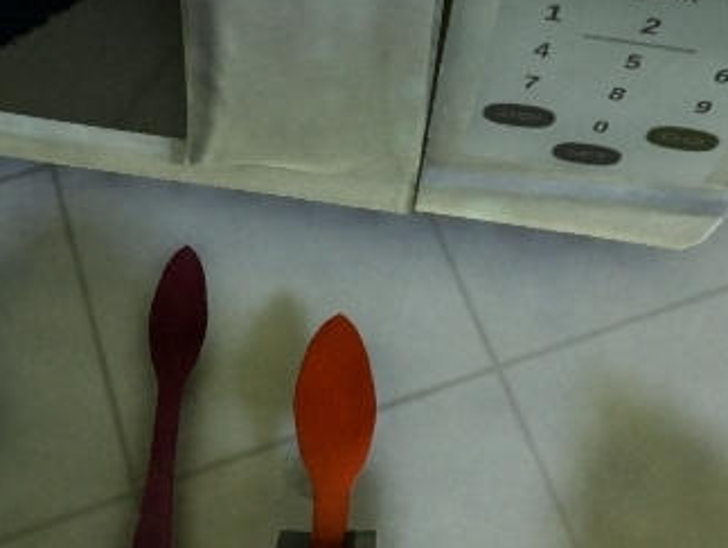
Guess how far the purple spoon seen at (x=156, y=522) is from the lens. (Unit: inches) Number only.
9.1
Compare the depth of point (x=219, y=368) and point (x=323, y=48); which is closer to the camera?
point (x=323, y=48)
Check whether the distance from the camera to point (x=39, y=524) is below 20 in. (yes/no)
yes
Guess how far point (x=206, y=181) is from the lens. (Unit: inches) Number only.
9.7
